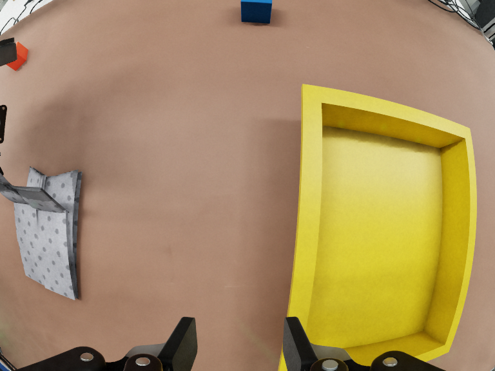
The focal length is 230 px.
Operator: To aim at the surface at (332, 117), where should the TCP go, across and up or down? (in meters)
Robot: Right 0.113 m, up 0.178 m
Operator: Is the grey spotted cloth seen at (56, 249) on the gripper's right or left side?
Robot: Left
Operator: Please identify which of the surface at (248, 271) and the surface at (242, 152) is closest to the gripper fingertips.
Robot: The surface at (248, 271)
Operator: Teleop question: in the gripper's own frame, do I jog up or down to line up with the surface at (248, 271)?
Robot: Down
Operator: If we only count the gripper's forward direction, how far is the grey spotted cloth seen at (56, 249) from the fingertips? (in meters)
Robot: Roughly 0.166 m
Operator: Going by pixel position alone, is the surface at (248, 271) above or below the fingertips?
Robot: Above
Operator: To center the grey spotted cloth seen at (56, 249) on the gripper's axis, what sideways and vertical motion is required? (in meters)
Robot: Left 0.298 m, down 0.011 m
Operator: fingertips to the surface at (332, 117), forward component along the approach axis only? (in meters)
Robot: Roughly 0.158 m
